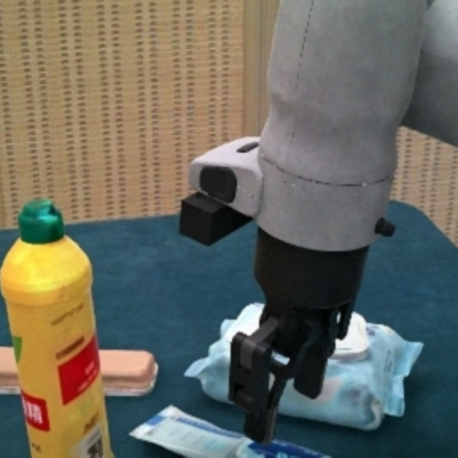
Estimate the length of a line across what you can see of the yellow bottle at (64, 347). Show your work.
Real span ≈ 5.8 cm
Edge pixels: (14, 353), (98, 343)
Span in the image = √((98 − 14)² + (353 − 343)²) = 85 px
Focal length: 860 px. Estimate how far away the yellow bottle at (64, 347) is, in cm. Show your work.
Distance from the camera = focal length × real span / span in the image = 860 × 5.8 / 85 = 58.7 cm
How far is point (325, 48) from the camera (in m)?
0.468
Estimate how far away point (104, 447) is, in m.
0.642
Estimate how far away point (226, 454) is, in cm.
66.8
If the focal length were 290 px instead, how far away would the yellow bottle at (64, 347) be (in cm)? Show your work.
Distance from the camera = focal length × real span / span in the image = 290 × 5.8 / 85 = 19.8 cm
